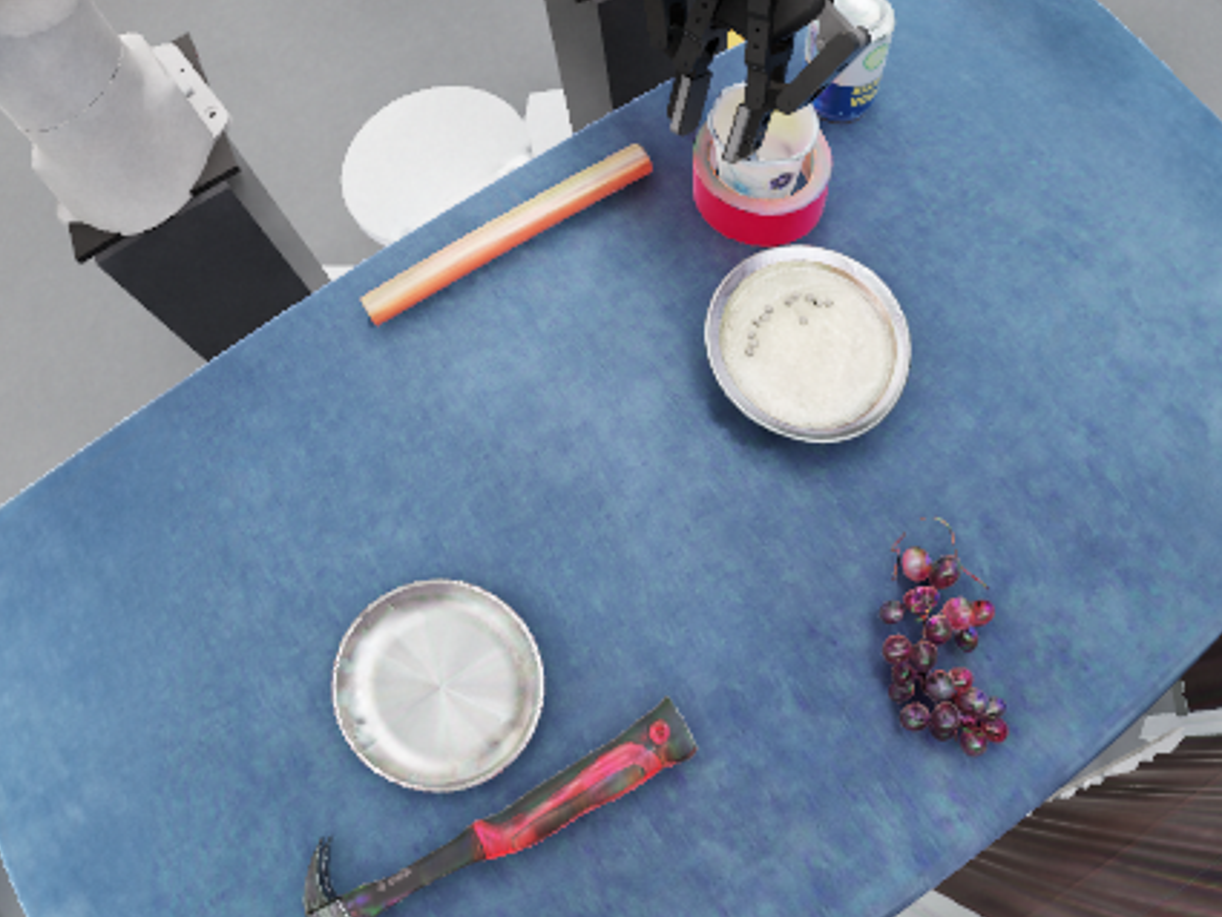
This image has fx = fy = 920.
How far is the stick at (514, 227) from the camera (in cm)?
68.4
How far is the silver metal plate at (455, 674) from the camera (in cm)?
59.5
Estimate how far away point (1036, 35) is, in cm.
66.0
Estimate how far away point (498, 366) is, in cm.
65.0
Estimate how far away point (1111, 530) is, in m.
0.514
